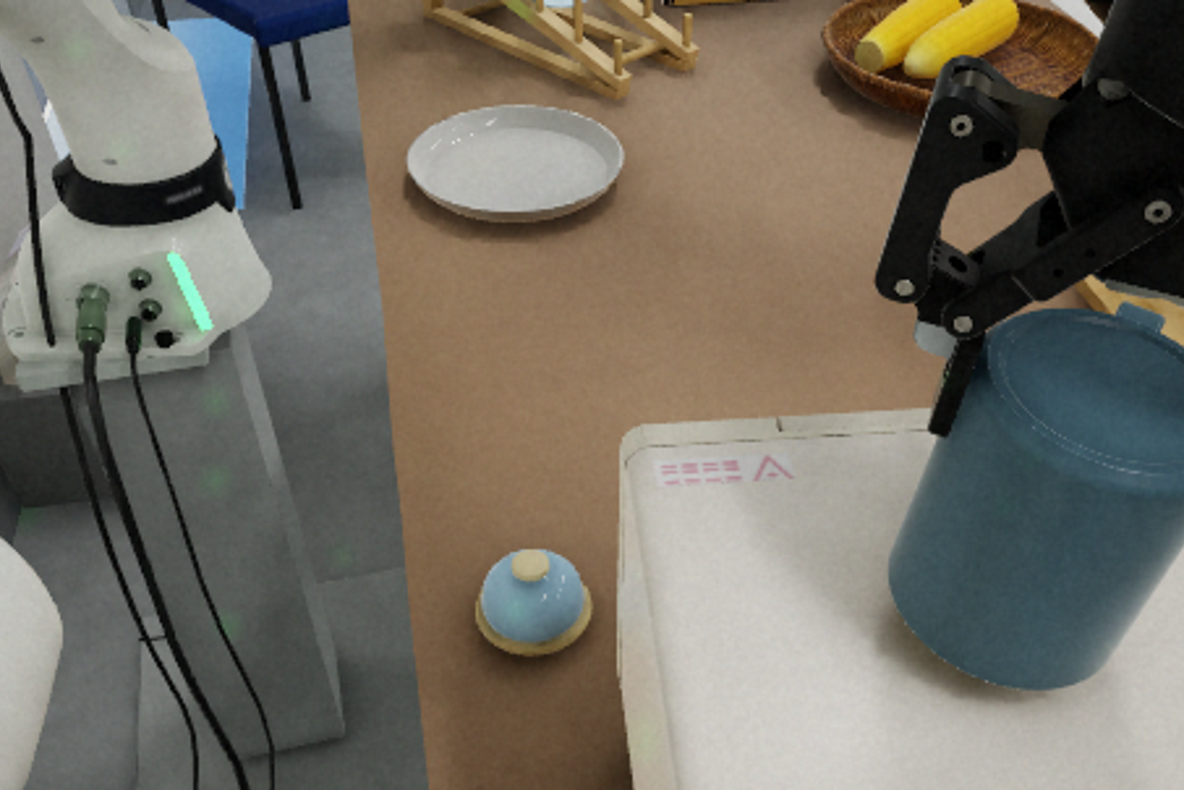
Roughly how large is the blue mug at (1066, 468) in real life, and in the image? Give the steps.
Real size ≈ 13.0 cm
Opposite edges: (941, 659), (1165, 318)
Apparent size = √((1165 - 941)² + (659 - 318)²) = 408 px
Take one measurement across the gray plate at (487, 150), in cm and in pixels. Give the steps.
Real size ≈ 18.5 cm
Opposite edges: (408, 163), (622, 163)
Apparent size = 622 - 408 = 214 px
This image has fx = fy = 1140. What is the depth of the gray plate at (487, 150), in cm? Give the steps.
Depth = focal length · real size / apparent size = 1140 · 18.5 / 214 = 98.6 cm
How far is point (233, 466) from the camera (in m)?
1.094
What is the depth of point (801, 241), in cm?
93.7
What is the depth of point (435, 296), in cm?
86.9
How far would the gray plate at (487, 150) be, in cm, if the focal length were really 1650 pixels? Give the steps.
Depth = focal length · real size / apparent size = 1650 · 18.5 / 214 = 142.6 cm
